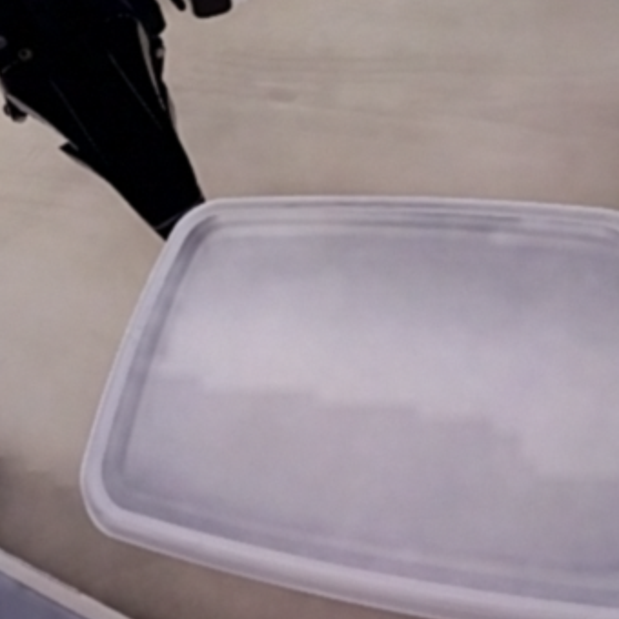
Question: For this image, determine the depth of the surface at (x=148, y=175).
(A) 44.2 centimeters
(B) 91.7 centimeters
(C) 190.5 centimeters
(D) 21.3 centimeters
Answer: D

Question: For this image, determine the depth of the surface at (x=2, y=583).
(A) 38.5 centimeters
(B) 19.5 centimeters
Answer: B

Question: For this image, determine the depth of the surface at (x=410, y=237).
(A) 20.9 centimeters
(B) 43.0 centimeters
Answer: A

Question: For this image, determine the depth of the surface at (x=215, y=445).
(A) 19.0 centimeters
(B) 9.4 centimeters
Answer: A

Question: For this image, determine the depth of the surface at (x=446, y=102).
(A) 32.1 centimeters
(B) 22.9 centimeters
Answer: A

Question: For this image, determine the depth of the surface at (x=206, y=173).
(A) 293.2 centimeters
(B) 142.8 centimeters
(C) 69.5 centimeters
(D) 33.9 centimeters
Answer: D

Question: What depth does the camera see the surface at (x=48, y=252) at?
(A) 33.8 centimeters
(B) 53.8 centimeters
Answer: A

